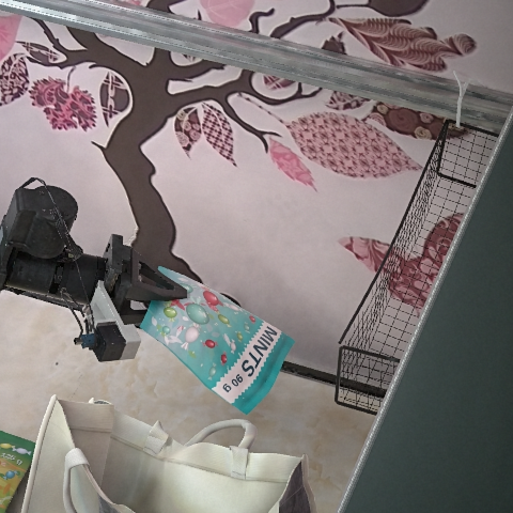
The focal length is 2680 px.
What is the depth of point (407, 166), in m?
3.029
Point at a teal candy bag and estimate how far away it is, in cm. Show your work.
Position in the image: (253, 361)
Opposite edges: (150, 303), (275, 380)
Apparent size = √((275 - 150)² + (380 - 303)²) = 147 px
True size ≈ 16.7 cm
Depth = focal length × true size / apparent size = 2680 × 16.7 / 147 = 304.5 cm
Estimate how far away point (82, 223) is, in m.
3.311
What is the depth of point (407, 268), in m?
3.136
